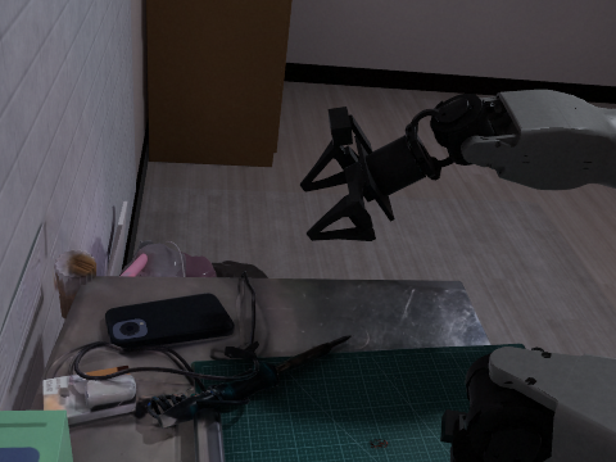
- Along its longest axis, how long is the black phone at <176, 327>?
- 16.0 cm
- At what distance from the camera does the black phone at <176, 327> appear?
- 91.1 cm
